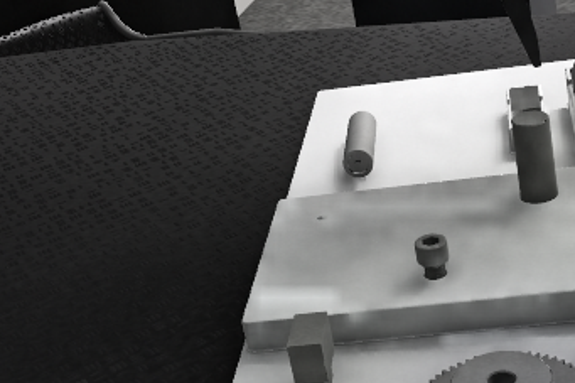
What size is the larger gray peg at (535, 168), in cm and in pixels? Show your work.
Physical span: about 4.0 cm
Opposite edges: (529, 111), (540, 203)
Span in the image = sqrt((540 - 529)^2 + (203 - 111)^2) = 93 px
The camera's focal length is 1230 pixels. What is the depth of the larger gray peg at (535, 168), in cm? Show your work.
Depth = focal length * physical span / span in the image = 1230 * 4.0 / 93 = 52.9 cm
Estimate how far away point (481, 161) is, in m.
0.602
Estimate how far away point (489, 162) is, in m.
0.599
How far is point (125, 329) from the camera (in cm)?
52.2
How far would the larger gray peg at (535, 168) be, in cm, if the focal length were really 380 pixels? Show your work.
Depth = focal length * physical span / span in the image = 380 * 4.0 / 93 = 16.3 cm
